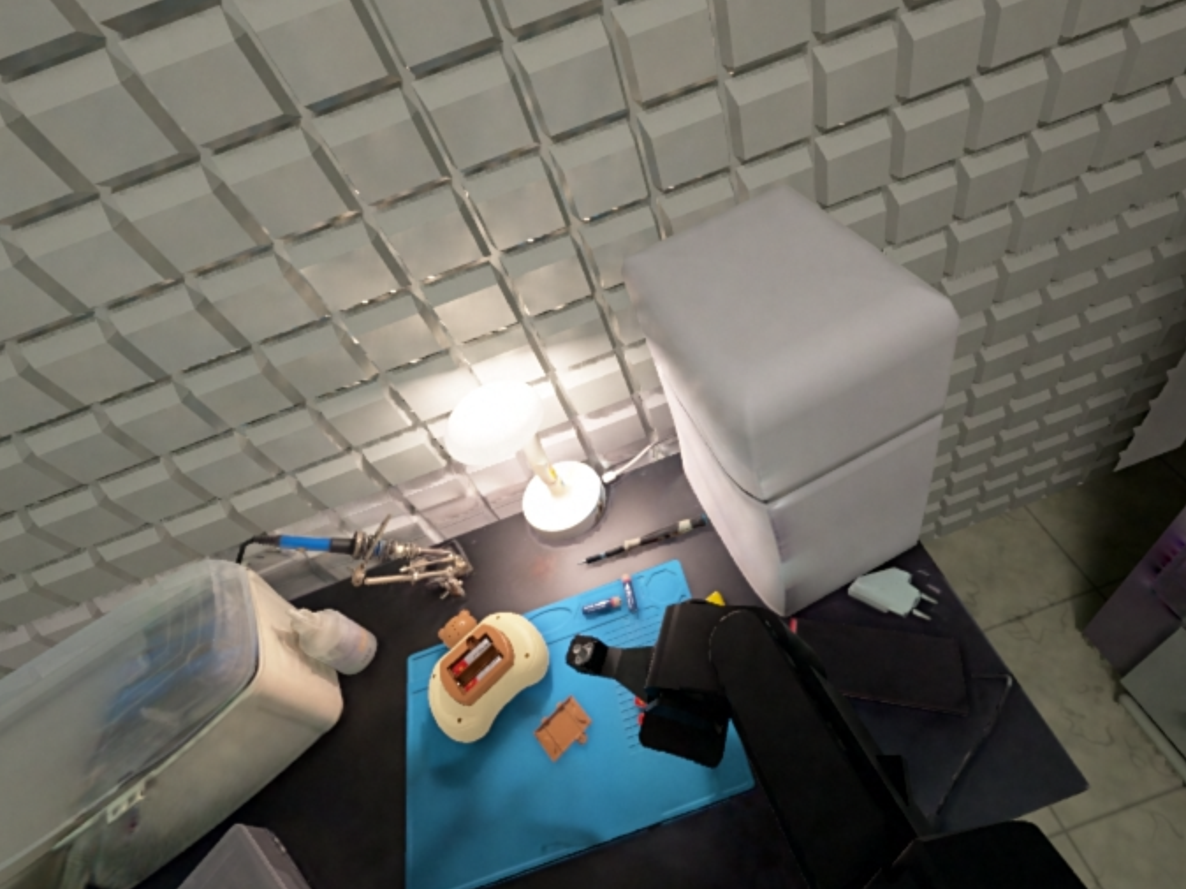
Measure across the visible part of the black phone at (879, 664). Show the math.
Physical size ≈ 6.4 cm
Opposite edges: (874, 700), (885, 630)
Apparent size = √((885 - 874)² + (700 - 630)²) = 71 px
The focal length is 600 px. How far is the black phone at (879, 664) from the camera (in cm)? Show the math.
Distance = focal length · physical size / apparent size = 600 · 6.4 / 71 = 54.1 cm
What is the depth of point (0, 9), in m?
0.368
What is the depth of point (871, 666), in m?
0.556
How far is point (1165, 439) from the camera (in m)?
1.309
